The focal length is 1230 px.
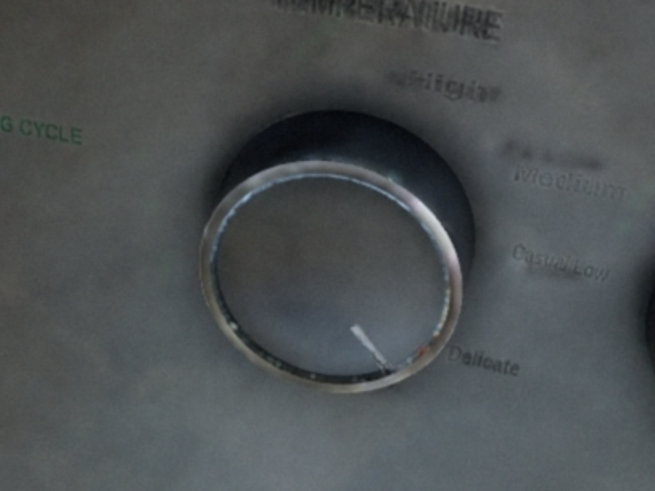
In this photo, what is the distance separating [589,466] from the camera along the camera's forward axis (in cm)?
26.1

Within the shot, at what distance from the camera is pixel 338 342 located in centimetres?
23.0

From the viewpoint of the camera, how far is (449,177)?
22.8cm

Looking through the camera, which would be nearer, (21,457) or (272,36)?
(272,36)

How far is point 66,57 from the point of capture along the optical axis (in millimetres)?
234

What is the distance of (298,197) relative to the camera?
0.217m

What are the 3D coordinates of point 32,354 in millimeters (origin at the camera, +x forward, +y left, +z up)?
(269, 64, -24)

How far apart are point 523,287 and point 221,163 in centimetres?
6.4

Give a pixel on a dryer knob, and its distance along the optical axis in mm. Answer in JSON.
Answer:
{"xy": [308, 269], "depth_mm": 222}

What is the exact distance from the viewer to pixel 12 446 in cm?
28.3

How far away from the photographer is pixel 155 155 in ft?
0.791

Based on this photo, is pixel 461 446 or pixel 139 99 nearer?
pixel 139 99

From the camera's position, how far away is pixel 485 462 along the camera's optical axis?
0.265m

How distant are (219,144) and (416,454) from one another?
0.081m

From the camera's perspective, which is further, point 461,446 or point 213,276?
point 461,446

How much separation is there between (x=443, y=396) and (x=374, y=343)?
0.035 m

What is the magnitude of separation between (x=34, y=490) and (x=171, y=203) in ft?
0.282

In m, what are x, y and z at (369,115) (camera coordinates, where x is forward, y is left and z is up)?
(0.228, -0.008, 0.024)
